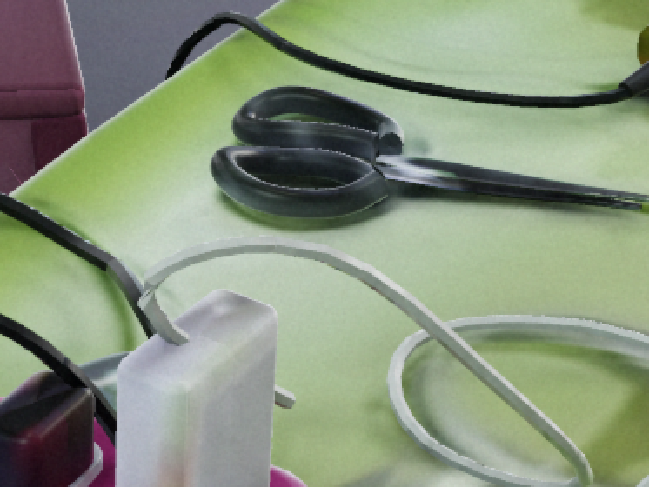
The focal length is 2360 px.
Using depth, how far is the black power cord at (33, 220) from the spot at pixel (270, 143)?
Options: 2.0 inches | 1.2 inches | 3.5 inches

3.5 inches

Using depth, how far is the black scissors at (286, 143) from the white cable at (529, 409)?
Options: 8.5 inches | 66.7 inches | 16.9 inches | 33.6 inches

8.5 inches

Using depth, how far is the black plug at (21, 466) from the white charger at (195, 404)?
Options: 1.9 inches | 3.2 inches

1.9 inches

